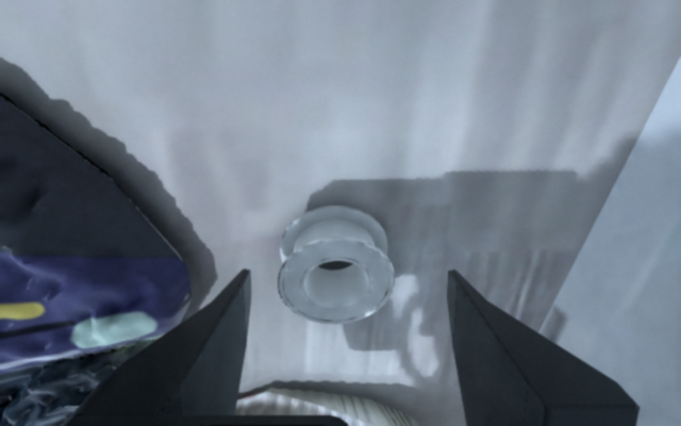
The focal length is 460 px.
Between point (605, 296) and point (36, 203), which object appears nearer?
point (36, 203)

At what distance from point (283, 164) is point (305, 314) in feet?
0.207

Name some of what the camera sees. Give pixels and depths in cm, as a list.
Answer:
- whitish spool (344,240): 16.9 cm

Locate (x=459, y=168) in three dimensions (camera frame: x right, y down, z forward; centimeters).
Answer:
(4.6, -1.7, 18.0)

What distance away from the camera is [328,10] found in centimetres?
14.5

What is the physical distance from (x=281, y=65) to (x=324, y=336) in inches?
5.47

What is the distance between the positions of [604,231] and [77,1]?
0.685 feet

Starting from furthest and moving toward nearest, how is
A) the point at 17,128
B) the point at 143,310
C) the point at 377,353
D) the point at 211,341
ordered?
the point at 377,353, the point at 143,310, the point at 17,128, the point at 211,341

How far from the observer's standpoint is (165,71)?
0.154 m

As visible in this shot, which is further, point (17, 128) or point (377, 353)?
point (377, 353)

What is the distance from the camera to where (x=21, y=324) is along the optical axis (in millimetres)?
154

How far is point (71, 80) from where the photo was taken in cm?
15.5

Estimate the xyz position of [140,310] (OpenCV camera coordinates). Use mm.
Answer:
(-75, 37, 174)

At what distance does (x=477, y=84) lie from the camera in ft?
0.525

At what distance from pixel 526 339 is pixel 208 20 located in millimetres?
133

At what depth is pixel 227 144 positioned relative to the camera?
0.171 metres

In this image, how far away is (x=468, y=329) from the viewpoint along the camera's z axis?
0.483ft

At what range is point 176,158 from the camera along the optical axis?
0.569 ft
